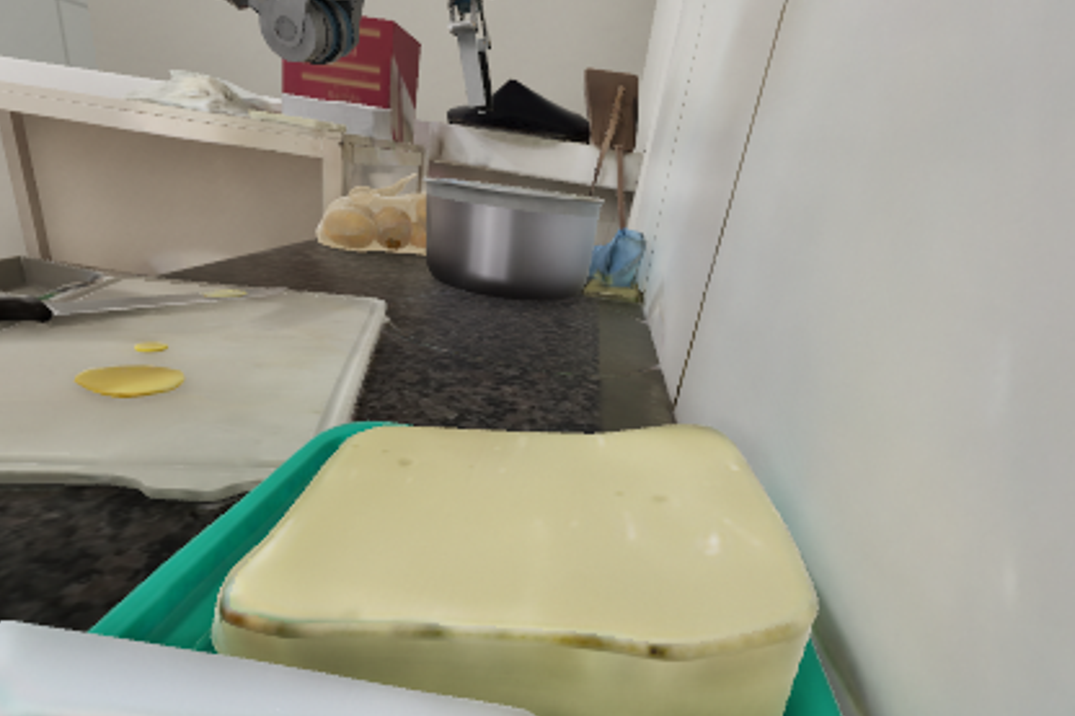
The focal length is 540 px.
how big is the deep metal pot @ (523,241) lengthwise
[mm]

222

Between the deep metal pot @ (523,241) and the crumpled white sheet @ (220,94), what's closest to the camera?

deep metal pot

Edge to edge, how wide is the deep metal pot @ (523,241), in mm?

136

